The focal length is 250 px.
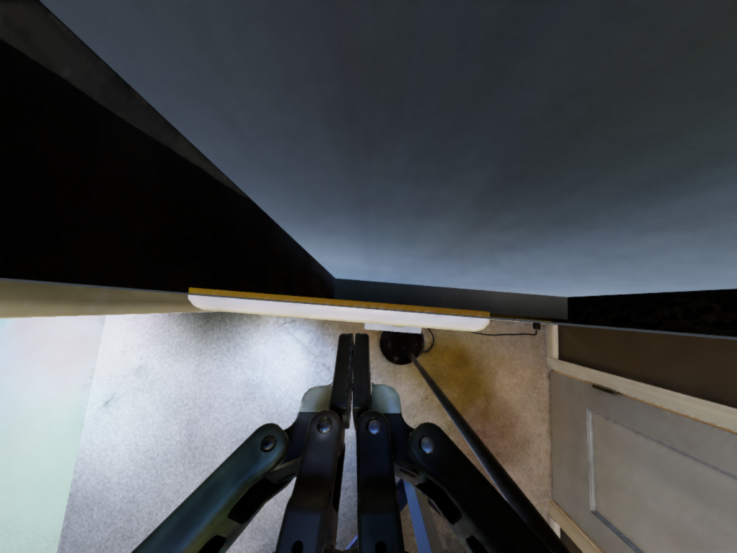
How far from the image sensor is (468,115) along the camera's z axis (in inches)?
6.95

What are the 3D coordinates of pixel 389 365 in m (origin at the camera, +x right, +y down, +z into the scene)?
(0.108, 0.454, 1.274)

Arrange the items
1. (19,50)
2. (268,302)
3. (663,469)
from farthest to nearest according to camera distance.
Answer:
(663,469)
(19,50)
(268,302)

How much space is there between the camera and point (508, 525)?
0.068m

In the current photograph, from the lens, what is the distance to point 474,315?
9.0cm

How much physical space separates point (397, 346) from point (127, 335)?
1.385m

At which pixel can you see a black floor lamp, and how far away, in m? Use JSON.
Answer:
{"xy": [396, 348], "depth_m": 1.245}

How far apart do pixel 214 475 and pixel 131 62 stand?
234mm

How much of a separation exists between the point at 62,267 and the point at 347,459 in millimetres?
1400

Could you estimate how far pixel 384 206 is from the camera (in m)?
0.345

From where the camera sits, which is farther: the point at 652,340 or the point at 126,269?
the point at 652,340

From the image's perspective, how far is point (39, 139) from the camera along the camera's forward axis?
130 millimetres

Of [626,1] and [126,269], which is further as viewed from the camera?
[126,269]

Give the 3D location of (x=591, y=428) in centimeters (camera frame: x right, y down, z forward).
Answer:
(92.7, 62.9, 103.4)

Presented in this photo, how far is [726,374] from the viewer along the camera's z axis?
657mm

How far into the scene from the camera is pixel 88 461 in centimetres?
120.4

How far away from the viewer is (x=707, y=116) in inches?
6.36

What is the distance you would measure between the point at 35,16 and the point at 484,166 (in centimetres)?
29.9
